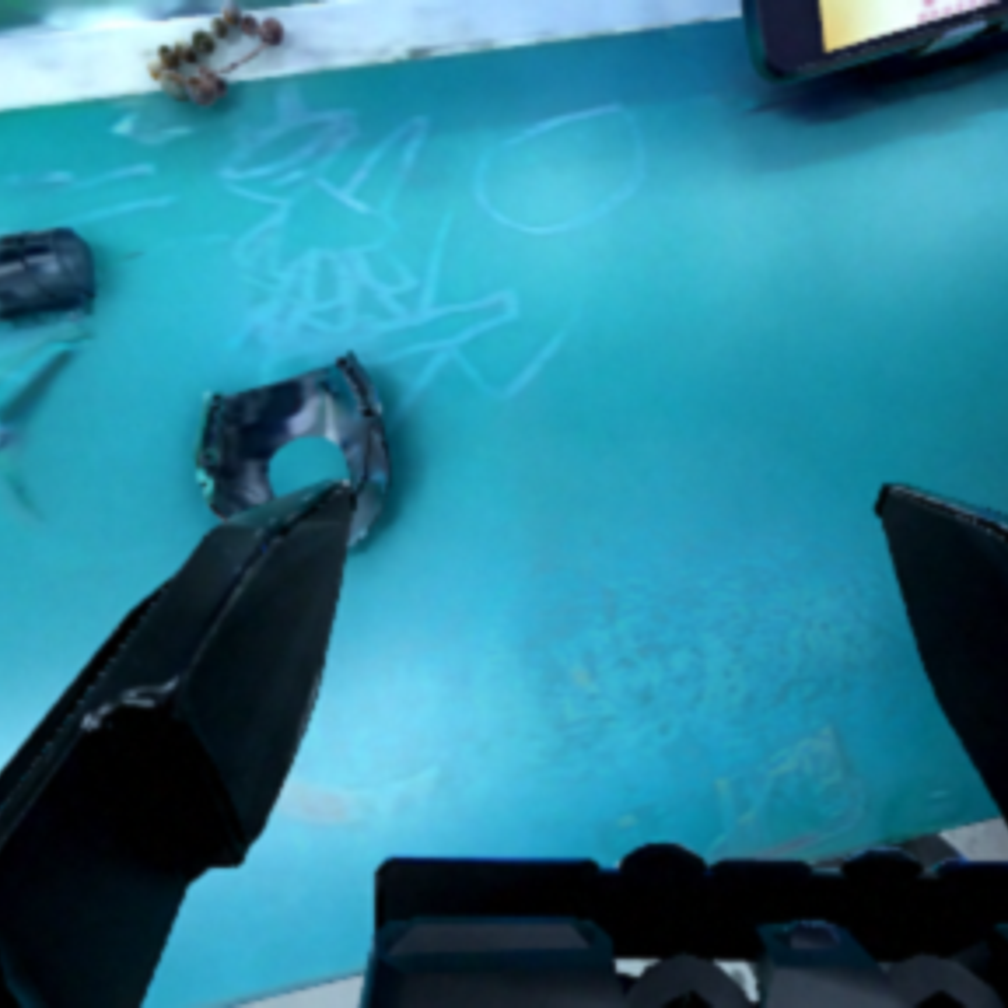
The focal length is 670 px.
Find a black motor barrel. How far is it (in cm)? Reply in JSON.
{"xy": [40, 281], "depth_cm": 21.0}
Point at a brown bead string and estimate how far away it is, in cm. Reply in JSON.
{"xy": [190, 85], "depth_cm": 24.0}
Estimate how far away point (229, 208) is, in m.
0.235
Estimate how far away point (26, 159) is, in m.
0.239
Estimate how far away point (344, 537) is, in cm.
10.0
